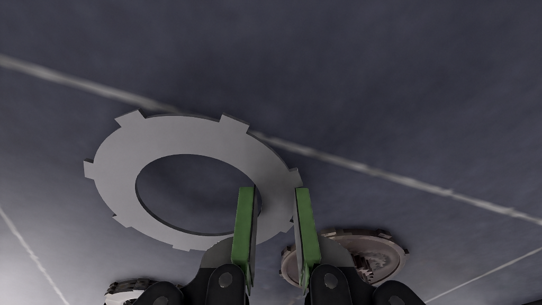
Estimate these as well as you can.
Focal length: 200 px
Horizontal alignment with the clutch plate near [111, 288] requires moving which way, left or right? Answer in a sentence. The side of the gripper that the clutch plate near [111, 288] is on is the left.
How far ahead along the tool axis is the clutch plate near [111, 288] from the TCP? Answer in a sentence. Along the gripper's pointing direction, the clutch plate near [111, 288] lies ahead of the fingertips by 1.3 cm.
